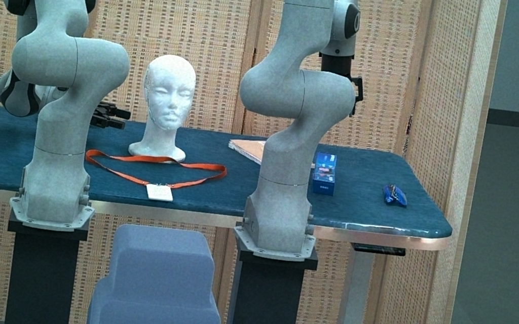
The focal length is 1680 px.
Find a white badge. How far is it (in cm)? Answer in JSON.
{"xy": [162, 194], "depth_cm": 398.7}
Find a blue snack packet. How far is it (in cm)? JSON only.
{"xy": [392, 197], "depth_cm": 422.5}
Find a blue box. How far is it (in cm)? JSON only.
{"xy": [327, 180], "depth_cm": 421.3}
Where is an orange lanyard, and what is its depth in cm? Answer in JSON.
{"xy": [144, 158], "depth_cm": 424.8}
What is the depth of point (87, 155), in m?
4.17
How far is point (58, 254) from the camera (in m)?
3.67
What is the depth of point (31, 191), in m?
3.60
